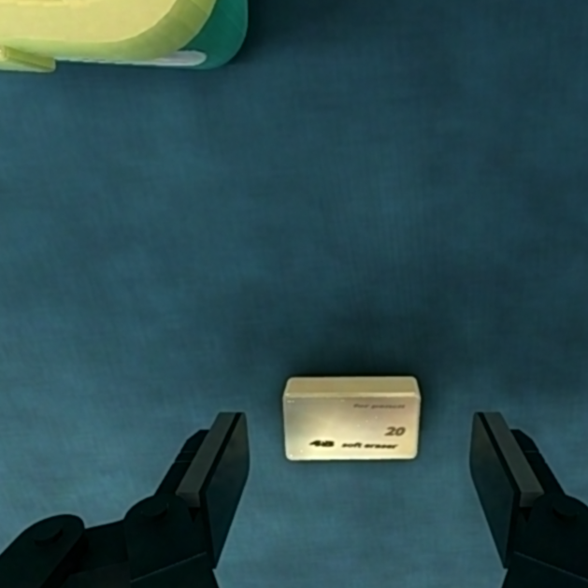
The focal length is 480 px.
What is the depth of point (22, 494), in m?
0.18
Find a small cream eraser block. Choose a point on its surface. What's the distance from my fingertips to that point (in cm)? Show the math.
Where the fingertips would meet: at (359, 439), depth: about 14.3 cm
Small cream eraser block: at (322, 423), depth: about 15.3 cm
Forward = object depth - fingertip depth = 15.3 - 14.3 = 1.0 cm
Right of the fingertips: about -1.2 cm
Down from the fingertips: about -0.3 cm
Total distance = sqrt(forward^2 + right^2 + down^2) = sqrt(1.0^2 + (-1.2)^2 + (-0.3)^2) = 1.6 cm
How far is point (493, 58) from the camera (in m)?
0.13
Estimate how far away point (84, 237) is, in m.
0.15
